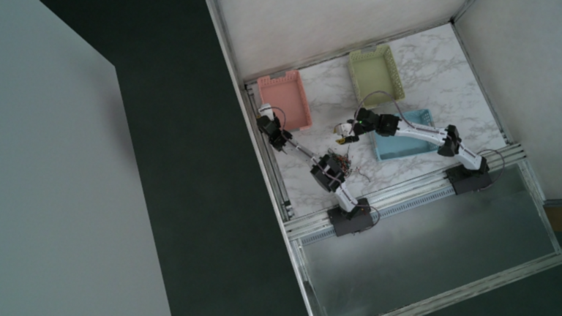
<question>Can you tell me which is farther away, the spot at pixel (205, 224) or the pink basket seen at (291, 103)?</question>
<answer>the spot at pixel (205, 224)</answer>
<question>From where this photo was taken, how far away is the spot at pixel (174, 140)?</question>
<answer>about 2.34 m</answer>
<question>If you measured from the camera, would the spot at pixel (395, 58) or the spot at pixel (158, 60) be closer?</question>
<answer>the spot at pixel (395, 58)</answer>
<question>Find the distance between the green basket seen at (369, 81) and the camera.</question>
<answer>about 1.58 m</answer>
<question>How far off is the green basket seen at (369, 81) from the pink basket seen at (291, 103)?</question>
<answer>about 0.42 m</answer>
